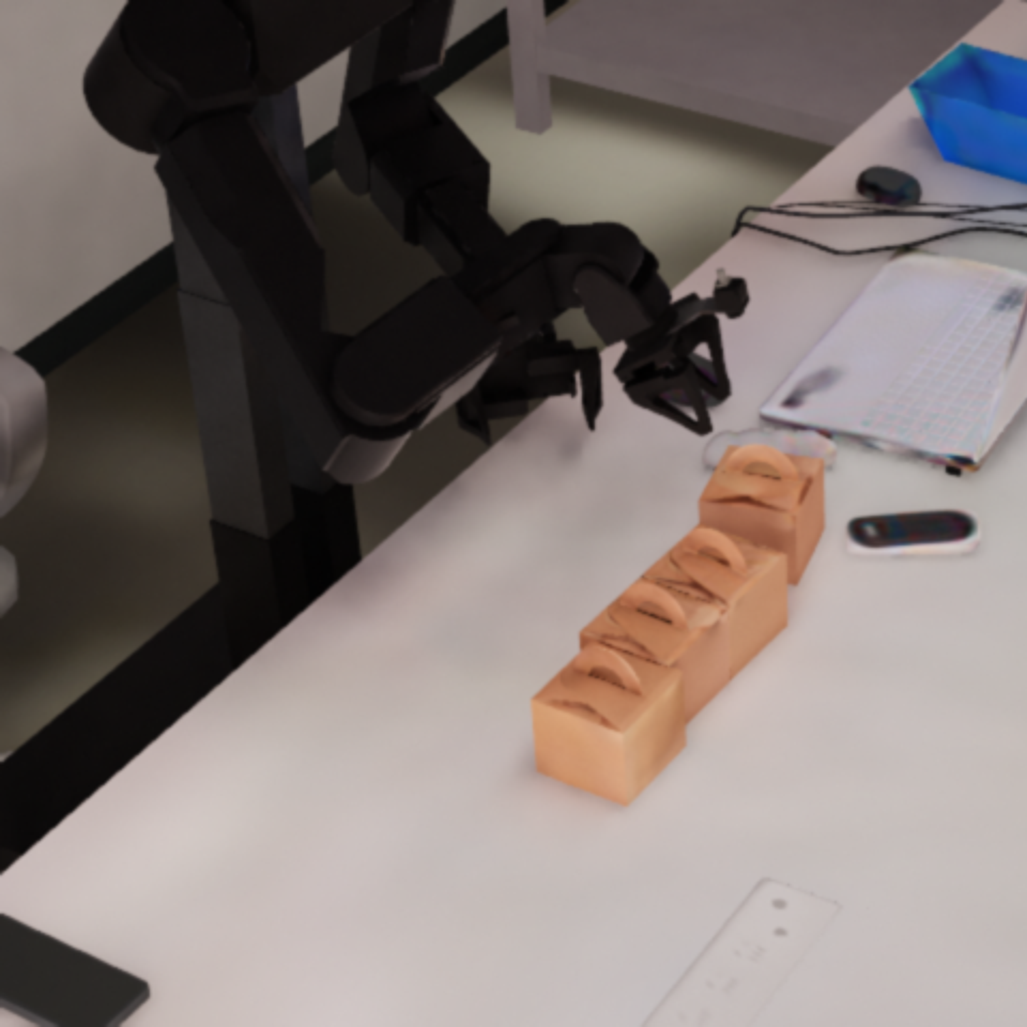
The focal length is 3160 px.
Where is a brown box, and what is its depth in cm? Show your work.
Position in the image: (668, 632)
Endpoints: (614, 600), (728, 682)
Span in pixels = sqrt((728 - 614)^2 + (682 - 600)^2) = 140 px
Physical span: about 13.0 cm
Depth = focal length * physical span / span in pixels = 3160 * 13.0 / 140 = 293.4 cm
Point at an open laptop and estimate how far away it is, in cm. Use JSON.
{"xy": [972, 336], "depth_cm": 329.3}
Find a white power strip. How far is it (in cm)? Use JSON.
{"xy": [760, 933], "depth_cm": 258.3}
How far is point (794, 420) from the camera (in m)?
3.177
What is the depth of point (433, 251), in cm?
331.9
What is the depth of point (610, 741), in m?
2.687
